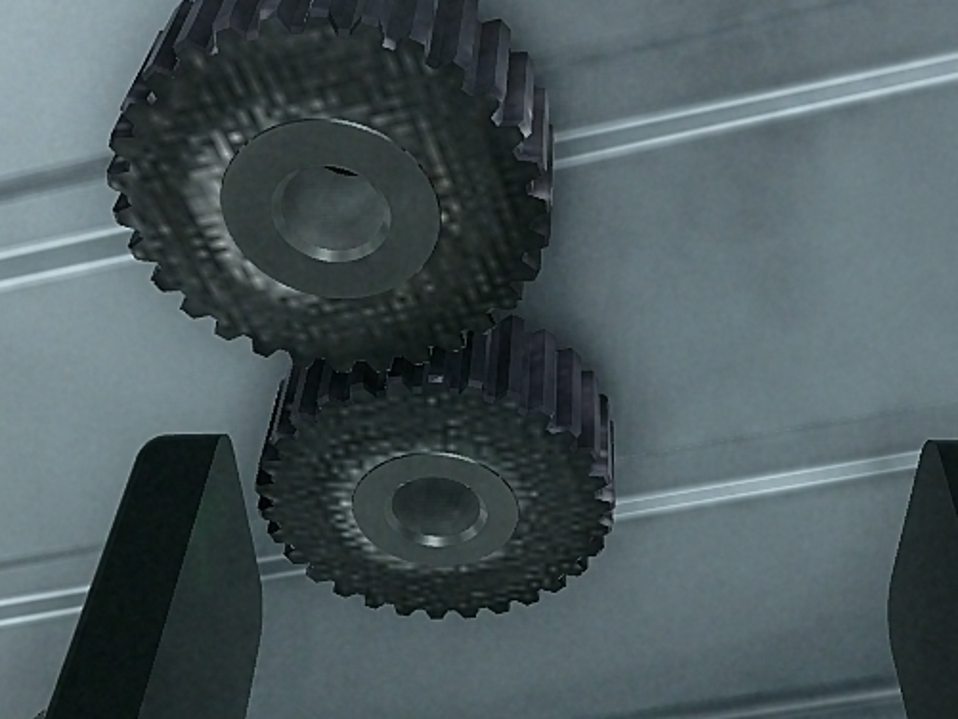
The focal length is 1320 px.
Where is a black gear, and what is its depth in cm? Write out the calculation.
Location: (526, 507)
Edges: (260, 517), (613, 440)
Apparent size = √((613 - 260)² + (517 - 440)²) = 361 px
Physical size ≈ 3.3 cm
Distance from the camera = focal length × physical size / apparent size = 1320 × 3.3 / 361 = 12.1 cm
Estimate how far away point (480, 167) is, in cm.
9.5
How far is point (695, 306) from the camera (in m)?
0.12
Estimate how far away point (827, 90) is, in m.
0.10
